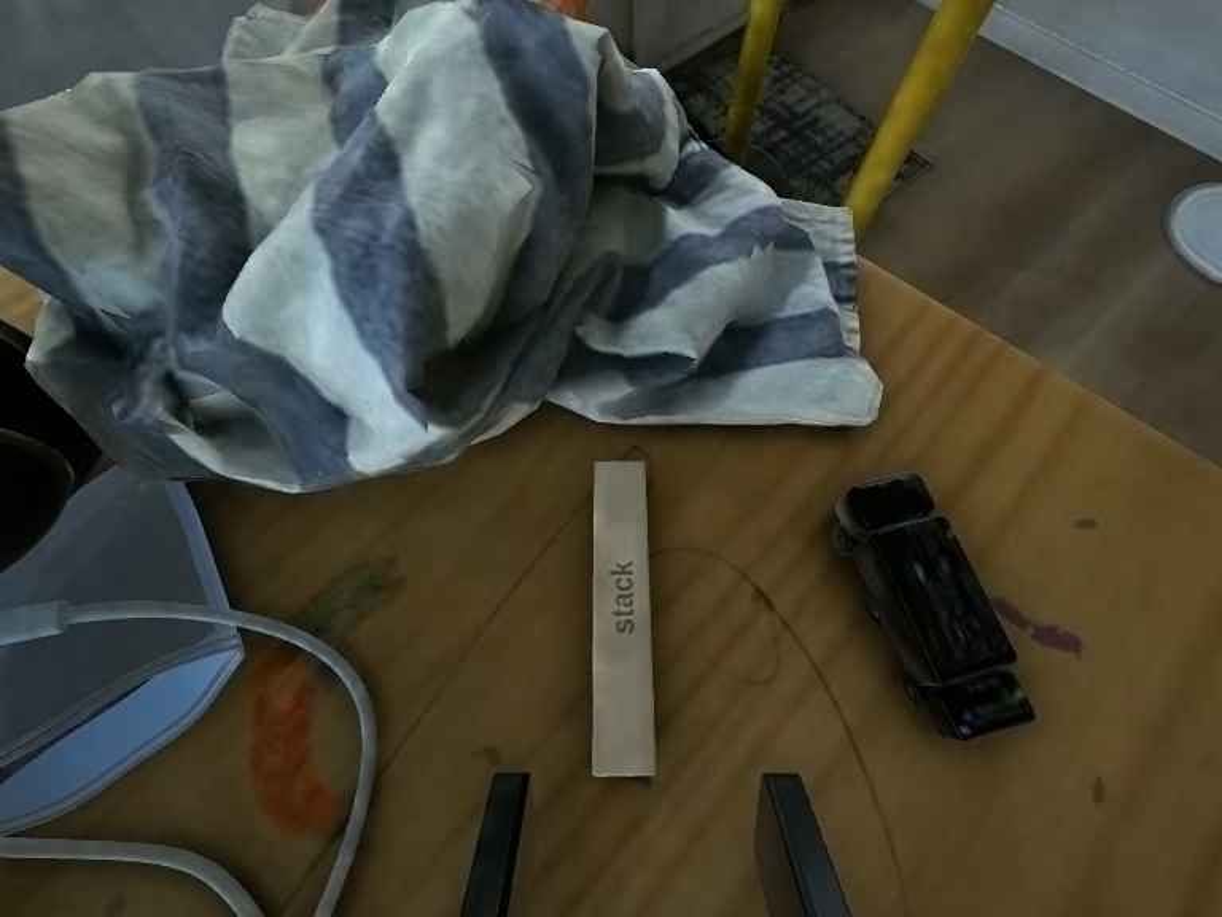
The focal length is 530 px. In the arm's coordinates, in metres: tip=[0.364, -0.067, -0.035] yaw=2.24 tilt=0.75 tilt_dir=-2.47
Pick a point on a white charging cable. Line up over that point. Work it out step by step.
White charging cable: pixel (23, 616)
Going straight down, the gripper lands at: (637, 770)
Error right in the image ≈ -0.139 m
Error up in the image ≈ 0.035 m
Image right, in the arm's axes = (cos(yaw), sin(yaw)) = (cos(2.24), sin(2.24)) = (-0.620, 0.784)
Image up, in the arm's axes = (-sin(yaw), cos(yaw)) = (-0.784, -0.620)
Move = error right * image right + error up * image up = -0.139 * (-0.620, 0.784) + 0.035 * (-0.784, -0.620) = (0.059, -0.131) m
New position = tip + move = (0.364, -0.067) + (0.059, -0.131) = (0.423, -0.198) m
Length of the move = sqrt(0.059^2 + (-0.131)^2) = 0.144 m
Lined up before moving (within 0.02 m)? 0.144 >= 0.02, so no
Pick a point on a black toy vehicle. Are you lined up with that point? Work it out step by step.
Black toy vehicle: pixel (952, 667)
Going straight down, the gripper lands at: (637, 770)
Error right in the image ≈ 0.078 m
Error up in the image ≈ 0.024 m
Image right, in the arm's axes = (cos(yaw), sin(yaw)) = (cos(2.24), sin(2.24)) = (-0.620, 0.784)
Image up, in the arm's axes = (-sin(yaw), cos(yaw)) = (-0.784, -0.620)
Move = error right * image right + error up * image up = 0.078 * (-0.620, 0.784) + 0.024 * (-0.784, -0.620) = (-0.067, 0.046) m
New position = tip + move = (0.364, -0.067) + (-0.067, 0.046) = (0.297, -0.021) m
Length of the move = sqrt((-0.067)^2 + 0.046^2) = 0.081 m
Lined up (within 0.02 m)? 0.081 >= 0.02, so no
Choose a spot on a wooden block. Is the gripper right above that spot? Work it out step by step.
Wooden block: pixel (619, 521)
Going straight down, the gripper lands at: (637, 770)
Error right in the image ≈ -0.005 m
Error up in the image ≈ 0.060 m
Image right, in the arm's axes = (cos(yaw), sin(yaw)) = (cos(2.24), sin(2.24)) = (-0.620, 0.784)
Image up, in the arm's axes = (-sin(yaw), cos(yaw)) = (-0.784, -0.620)
Move = error right * image right + error up * image up = -0.005 * (-0.620, 0.784) + 0.060 * (-0.784, -0.620) = (-0.044, -0.041) m
New position = tip + move = (0.364, -0.067) + (-0.044, -0.041) = (0.320, -0.108) m
Length of the move = sqrt((-0.044)^2 + (-0.041)^2) = 0.060 m
Lined up (within 0.02 m)? 0.060 >= 0.02, so no
